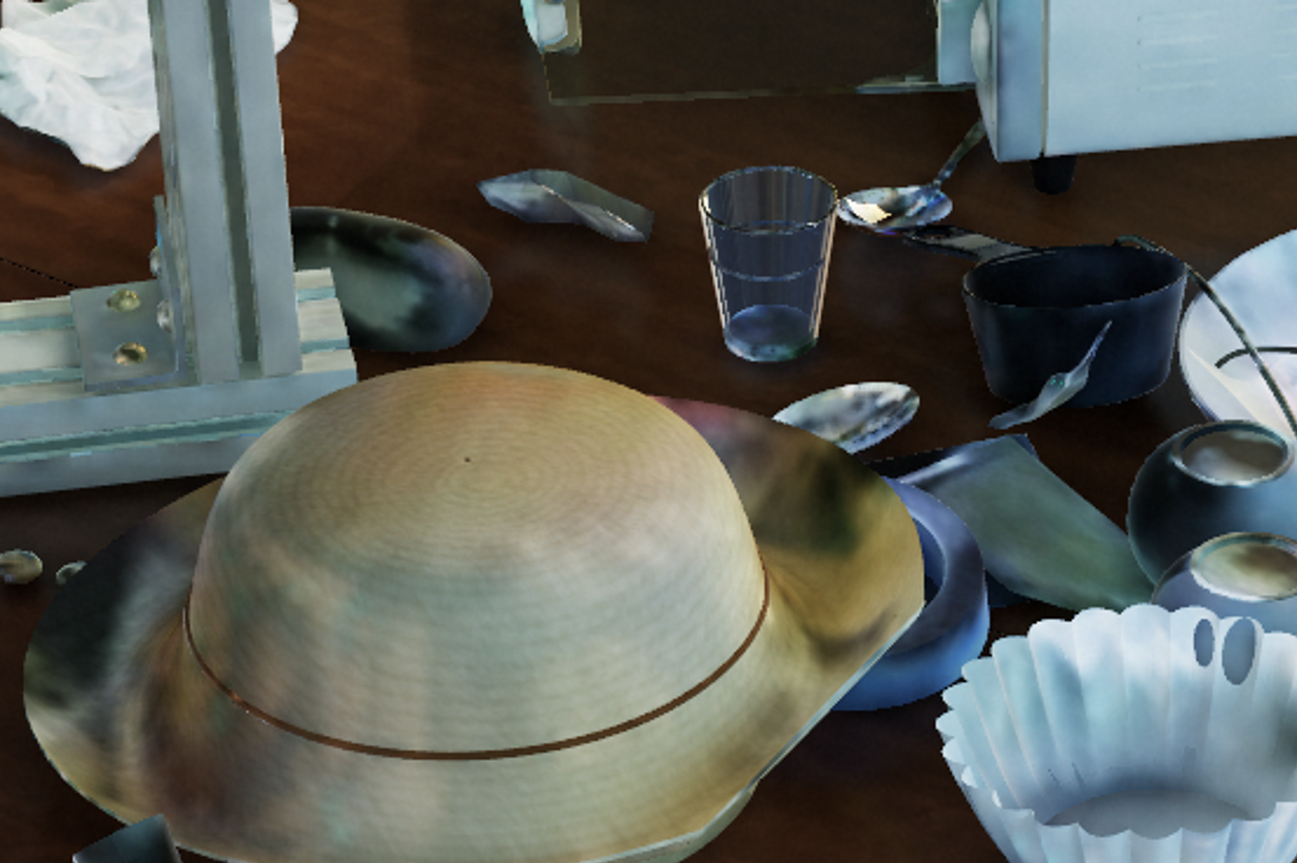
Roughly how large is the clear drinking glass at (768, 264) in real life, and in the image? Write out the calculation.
Actual size ≈ 7.5 cm
Edges: (768, 167), (768, 363)
Apparent size = 363 - 167 = 196 px
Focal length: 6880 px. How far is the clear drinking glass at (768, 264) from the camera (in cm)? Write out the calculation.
Distance from the camera = focal length · actual size / apparent size = 6880 · 7.5 / 196 = 263.3 cm
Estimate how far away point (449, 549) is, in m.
2.269
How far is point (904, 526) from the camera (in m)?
2.370
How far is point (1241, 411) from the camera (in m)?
2.533
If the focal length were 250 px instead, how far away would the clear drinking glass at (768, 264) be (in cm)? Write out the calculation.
Distance from the camera = focal length · actual size / apparent size = 250 · 7.5 / 196 = 9.6 cm
